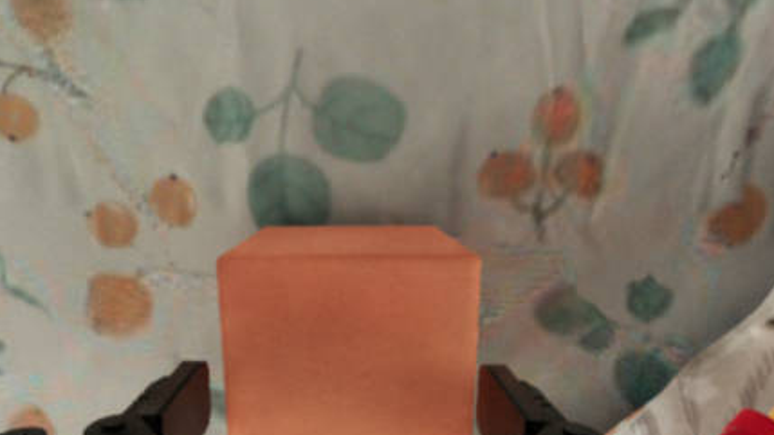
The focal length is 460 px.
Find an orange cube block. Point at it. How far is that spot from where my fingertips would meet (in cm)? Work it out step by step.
Where the fingertips would meet: at (342, 383), depth ≈ 15.2 cm
Orange cube block: at (322, 316), depth ≈ 12.5 cm
Forward = object depth - fingertip depth = 12.5 - 15.2 = -2.7 cm
Right of the fingertips ≈ -0.6 cm
Down from the fingertips ≈ -2.4 cm
Straight-line distance = √(forward² + right² + down²) = √((-2.7)² + (-0.6)² + (-2.4)²) = 3.7 cm
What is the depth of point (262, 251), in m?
0.129
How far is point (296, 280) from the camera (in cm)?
12.3
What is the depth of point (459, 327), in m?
0.124
